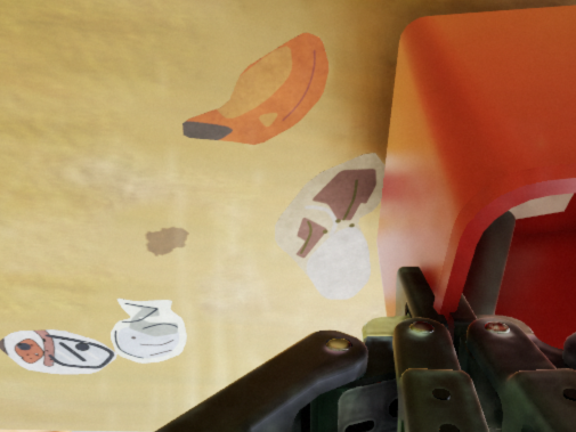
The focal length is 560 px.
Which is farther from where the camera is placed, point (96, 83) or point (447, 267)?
point (96, 83)

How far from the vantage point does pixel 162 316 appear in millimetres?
300

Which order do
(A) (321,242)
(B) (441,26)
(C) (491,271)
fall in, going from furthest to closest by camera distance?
1. (A) (321,242)
2. (C) (491,271)
3. (B) (441,26)

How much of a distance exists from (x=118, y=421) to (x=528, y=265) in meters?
0.275

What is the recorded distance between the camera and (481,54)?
15.2 centimetres

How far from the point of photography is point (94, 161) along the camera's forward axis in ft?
0.753

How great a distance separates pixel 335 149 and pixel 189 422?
0.159m

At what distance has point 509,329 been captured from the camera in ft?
0.381

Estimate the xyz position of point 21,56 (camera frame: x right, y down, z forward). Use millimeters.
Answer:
(-92, -55, 198)

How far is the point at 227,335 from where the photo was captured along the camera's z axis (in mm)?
316

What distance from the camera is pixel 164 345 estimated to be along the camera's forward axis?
31.8 centimetres

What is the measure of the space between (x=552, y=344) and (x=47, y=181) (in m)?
0.216

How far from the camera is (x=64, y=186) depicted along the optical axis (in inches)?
9.34

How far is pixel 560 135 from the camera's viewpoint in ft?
0.384

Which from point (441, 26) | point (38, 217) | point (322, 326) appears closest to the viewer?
point (441, 26)

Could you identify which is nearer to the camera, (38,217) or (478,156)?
(478,156)

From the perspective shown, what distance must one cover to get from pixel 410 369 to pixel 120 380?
0.280 m

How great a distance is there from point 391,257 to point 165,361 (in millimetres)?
178

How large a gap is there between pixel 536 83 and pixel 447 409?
3.49 inches

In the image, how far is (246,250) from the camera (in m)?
0.270

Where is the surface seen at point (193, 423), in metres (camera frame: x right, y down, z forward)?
(-0.015, 0.033, 0.091)

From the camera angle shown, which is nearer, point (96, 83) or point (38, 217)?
point (96, 83)

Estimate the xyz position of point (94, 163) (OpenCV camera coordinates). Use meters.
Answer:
(-0.078, -0.021, 0.230)
